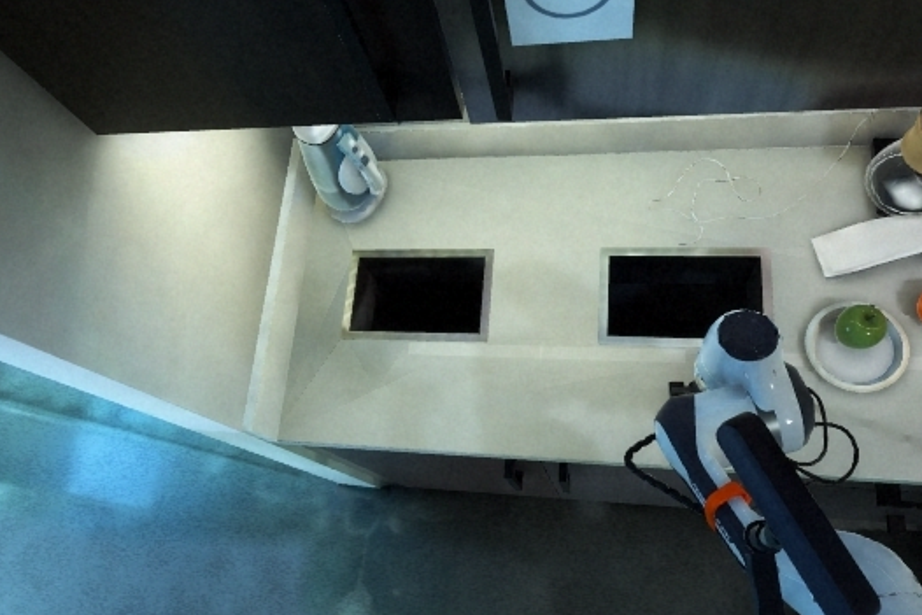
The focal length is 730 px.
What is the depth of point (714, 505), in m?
0.81
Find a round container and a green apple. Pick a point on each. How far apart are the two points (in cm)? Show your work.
Round container: at (905, 191), depth ≈ 117.3 cm
Green apple: at (859, 318), depth ≈ 114.6 cm
Difference in the image plane ≈ 22.0 cm
Depth difference = 117.3 - 114.6 = 2.7 cm
Straight-line distance = √(difference in the image plane² + depth difference²) = √(22.0² + 2.7²) = 22.2 cm
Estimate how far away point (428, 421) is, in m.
1.31
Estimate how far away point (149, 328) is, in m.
1.01
